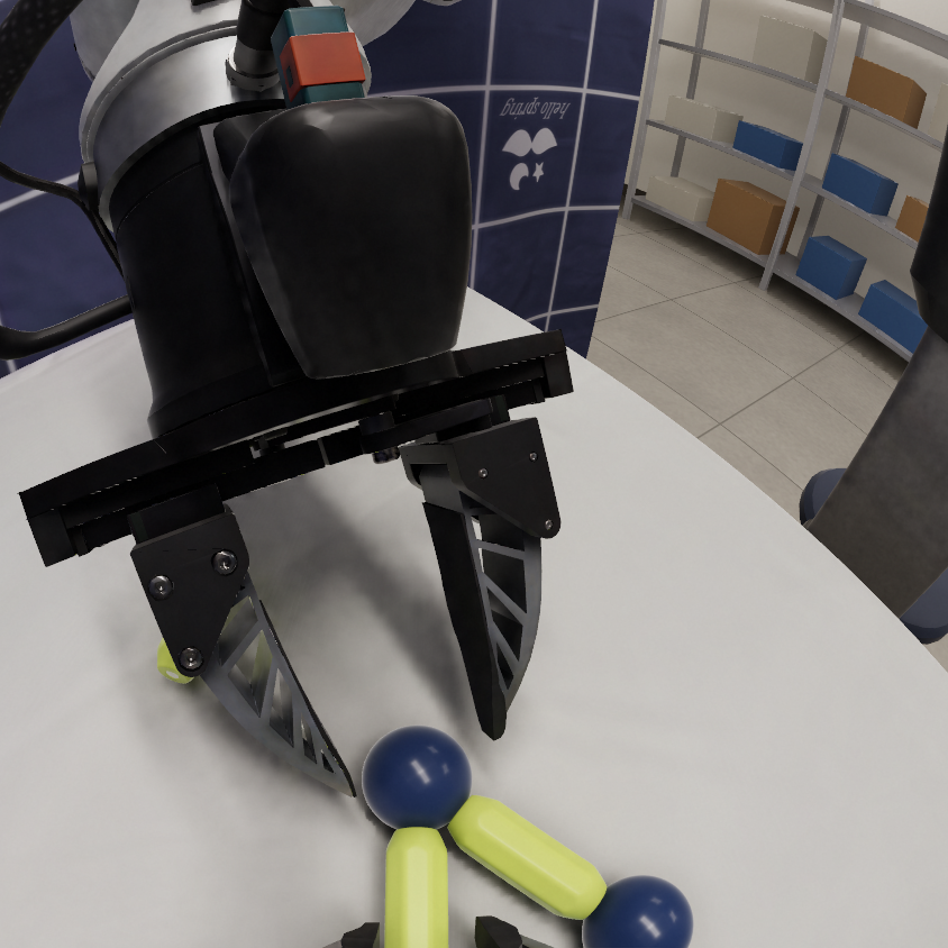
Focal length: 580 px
Is the surface at x=889, y=485 less than 20 centimeters away from the gripper tips or not? Write 1 for yes and 0 for no.
Answer:
0
Is the yellow-green stick at x=509, y=847 less than 5 centimeters away from the gripper tips or not? Write 1 for yes and 0 for no.
Answer:
1
Is the dark blue ball at x=415, y=773 less than 12 centimeters away from the gripper tips or not? Write 1 for yes and 0 for no.
Answer:
1
Is the surface at x=406, y=790 less than 10 centimeters away from the gripper tips or not? Write 1 for yes and 0 for no.
Answer:
1
Is the surface at x=19, y=932 less than 30 centimeters away from the gripper tips or not? Write 1 for yes and 0 for no.
Answer:
1
